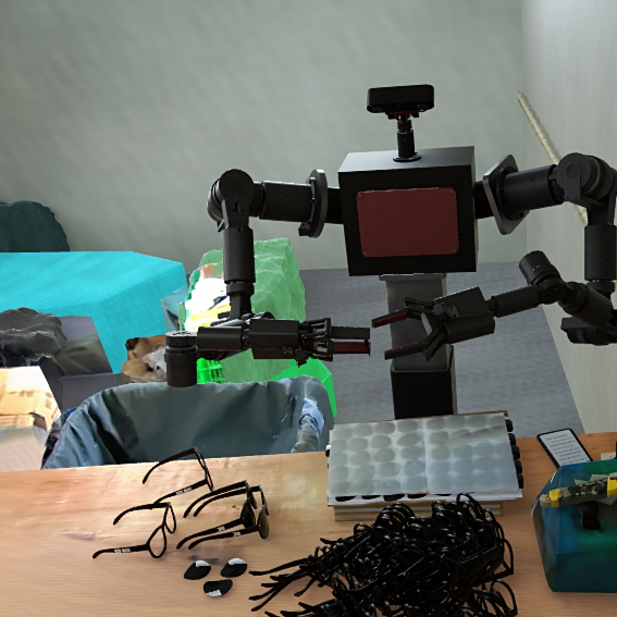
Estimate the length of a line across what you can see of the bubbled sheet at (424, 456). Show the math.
True span: about 39.3 cm
Edge pixels: (328, 462), (512, 451)
Span in the image = sqrt((512 - 328)^2 + (462 - 451)^2) = 184 px
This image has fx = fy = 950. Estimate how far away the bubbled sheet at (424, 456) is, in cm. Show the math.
Depth = focal length * true span / span in the image = 950 * 39.3 / 184 = 202.9 cm
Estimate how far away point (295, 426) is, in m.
2.628
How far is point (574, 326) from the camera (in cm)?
217.6
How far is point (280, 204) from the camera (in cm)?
227.2
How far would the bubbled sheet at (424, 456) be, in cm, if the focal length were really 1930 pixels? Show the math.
Depth = focal length * true span / span in the image = 1930 * 39.3 / 184 = 412.2 cm
